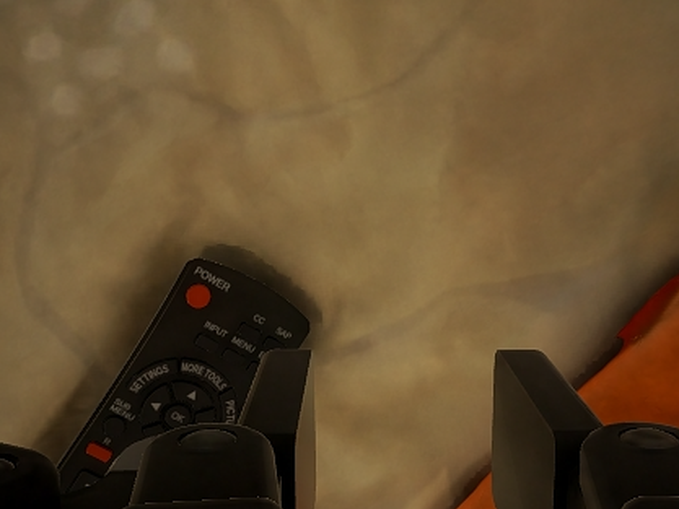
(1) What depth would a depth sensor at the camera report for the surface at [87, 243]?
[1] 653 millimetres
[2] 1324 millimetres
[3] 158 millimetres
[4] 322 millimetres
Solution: 4
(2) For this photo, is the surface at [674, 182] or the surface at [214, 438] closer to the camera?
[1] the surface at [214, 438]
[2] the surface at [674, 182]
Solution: 1
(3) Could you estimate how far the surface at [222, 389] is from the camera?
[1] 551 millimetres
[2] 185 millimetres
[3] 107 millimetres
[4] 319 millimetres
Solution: 4
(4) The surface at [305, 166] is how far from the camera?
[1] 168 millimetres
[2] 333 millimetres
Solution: 2
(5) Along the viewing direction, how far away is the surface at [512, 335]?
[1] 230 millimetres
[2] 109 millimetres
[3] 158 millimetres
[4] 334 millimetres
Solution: 4
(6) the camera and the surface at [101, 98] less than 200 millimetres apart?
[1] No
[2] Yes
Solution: 1
